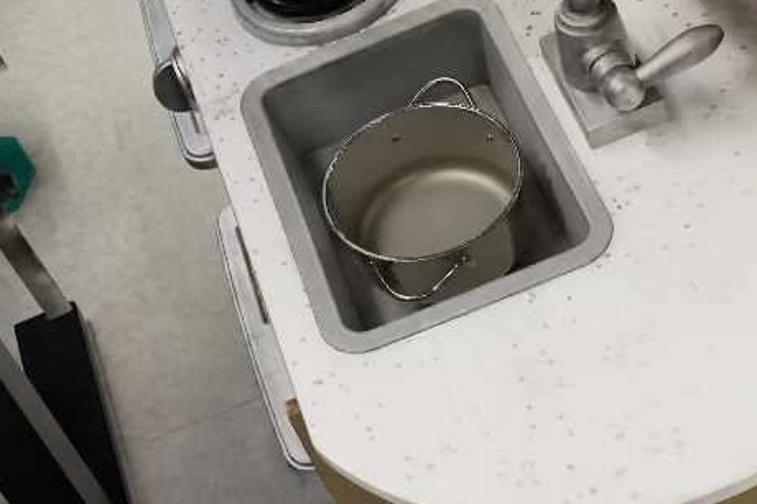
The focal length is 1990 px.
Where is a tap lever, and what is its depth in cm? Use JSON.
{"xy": [616, 65], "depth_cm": 120.0}
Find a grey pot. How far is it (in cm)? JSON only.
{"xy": [410, 214], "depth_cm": 132.9}
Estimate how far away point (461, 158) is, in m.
1.334
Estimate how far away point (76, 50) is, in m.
2.315
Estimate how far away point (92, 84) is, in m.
2.266
